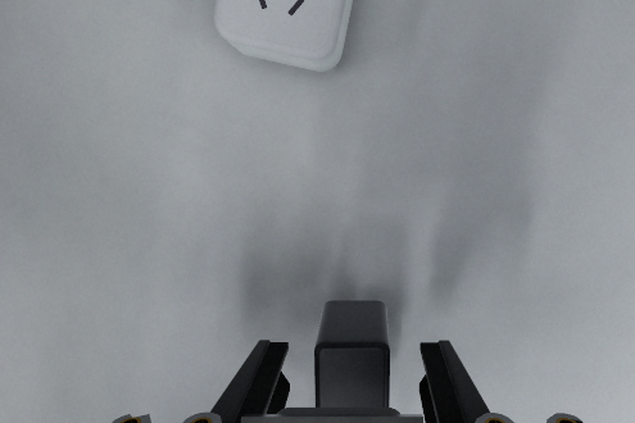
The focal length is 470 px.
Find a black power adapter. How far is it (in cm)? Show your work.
Pixel: (349, 348)
Endpoints: (314, 353), (389, 353)
Size in the image = 389 - 314 = 75 px
True size ≈ 2.9 cm
Depth = focal length * true size / size in the image = 470 * 2.9 / 75 = 18.2 cm
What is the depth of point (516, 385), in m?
0.248
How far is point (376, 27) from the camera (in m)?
0.217
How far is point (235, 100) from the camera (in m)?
0.222
